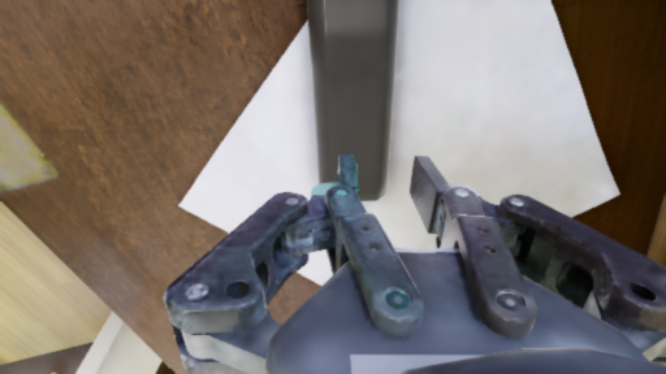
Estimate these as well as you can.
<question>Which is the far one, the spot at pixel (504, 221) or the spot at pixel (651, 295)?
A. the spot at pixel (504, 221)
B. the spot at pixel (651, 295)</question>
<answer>A</answer>
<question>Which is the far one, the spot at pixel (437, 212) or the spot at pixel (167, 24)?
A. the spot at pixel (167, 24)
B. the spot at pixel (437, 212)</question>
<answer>A</answer>
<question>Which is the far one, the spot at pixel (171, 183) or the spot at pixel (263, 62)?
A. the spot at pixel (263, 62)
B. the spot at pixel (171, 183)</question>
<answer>B</answer>
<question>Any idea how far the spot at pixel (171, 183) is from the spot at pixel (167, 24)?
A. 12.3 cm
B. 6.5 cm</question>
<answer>A</answer>
